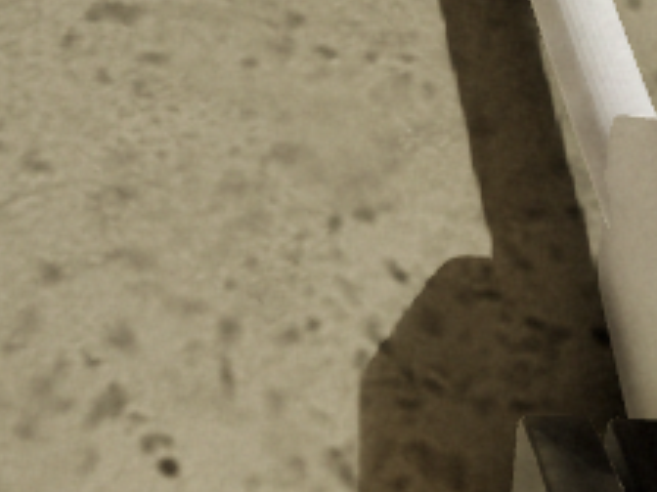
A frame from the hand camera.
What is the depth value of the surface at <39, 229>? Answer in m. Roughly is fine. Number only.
0.20

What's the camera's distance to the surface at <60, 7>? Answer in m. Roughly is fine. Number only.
0.22

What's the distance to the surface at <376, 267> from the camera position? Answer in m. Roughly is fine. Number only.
0.20

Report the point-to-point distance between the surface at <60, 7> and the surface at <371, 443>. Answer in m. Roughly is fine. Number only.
0.08

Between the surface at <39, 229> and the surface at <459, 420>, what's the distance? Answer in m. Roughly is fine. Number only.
0.06

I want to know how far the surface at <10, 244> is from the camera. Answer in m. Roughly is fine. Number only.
0.20

